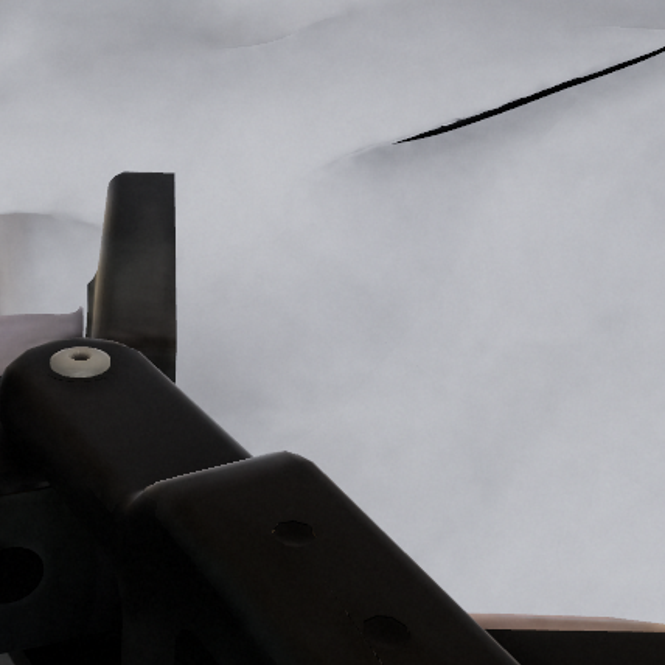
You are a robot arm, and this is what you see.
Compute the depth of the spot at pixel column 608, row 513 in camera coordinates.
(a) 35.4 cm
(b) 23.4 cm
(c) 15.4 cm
(a)
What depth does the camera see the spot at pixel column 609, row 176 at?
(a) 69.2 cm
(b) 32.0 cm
(b)
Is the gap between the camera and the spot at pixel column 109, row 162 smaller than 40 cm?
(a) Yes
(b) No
(a)
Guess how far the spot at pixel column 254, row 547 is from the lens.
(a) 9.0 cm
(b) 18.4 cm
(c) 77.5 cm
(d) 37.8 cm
(a)
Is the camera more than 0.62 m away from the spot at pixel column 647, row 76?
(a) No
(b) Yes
(a)
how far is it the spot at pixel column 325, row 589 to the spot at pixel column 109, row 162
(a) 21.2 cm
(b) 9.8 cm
(a)
